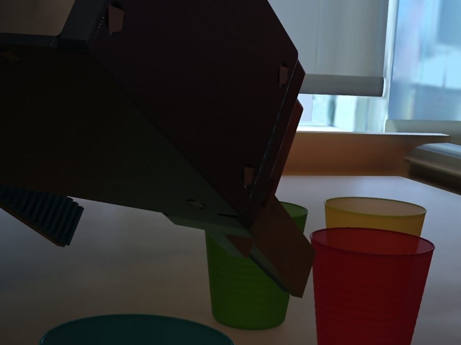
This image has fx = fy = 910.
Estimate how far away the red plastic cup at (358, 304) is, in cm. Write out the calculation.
Real size ≈ 6.2 cm
Endpoints: (314, 300), (418, 310)
Size in pixels = √((418 - 314)² + (310 - 300)²) = 104 px
Depth = focal length · real size / size in pixels = 910 · 6.2 / 104 = 54.2 cm
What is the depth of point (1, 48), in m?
0.157
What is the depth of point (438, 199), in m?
1.226
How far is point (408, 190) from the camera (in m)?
1.288
